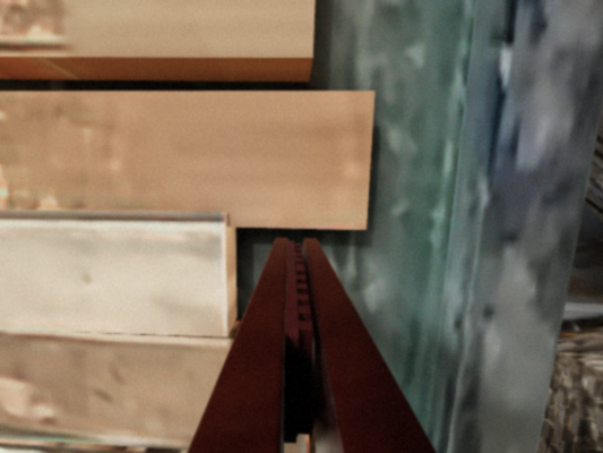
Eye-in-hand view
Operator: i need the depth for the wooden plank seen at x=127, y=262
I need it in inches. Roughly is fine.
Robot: 4 in.
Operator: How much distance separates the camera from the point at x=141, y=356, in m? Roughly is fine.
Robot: 0.10 m.
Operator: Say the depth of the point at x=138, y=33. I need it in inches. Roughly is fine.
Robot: 3 in.
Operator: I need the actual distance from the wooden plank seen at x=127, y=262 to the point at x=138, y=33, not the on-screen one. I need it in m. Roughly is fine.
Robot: 0.09 m.
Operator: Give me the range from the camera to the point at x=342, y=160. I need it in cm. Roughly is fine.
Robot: 10 cm.
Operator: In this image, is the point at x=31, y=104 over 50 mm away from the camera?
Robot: Yep.
